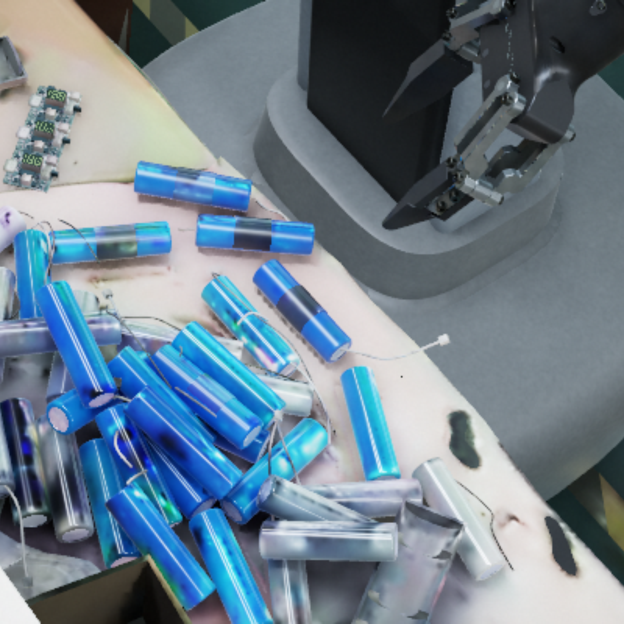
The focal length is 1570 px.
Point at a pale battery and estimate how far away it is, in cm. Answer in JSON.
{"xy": [358, 538], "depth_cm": 73.1}
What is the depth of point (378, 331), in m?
0.85
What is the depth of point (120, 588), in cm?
69.6
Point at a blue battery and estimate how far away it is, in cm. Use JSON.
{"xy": [173, 440], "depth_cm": 75.0}
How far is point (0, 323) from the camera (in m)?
0.77
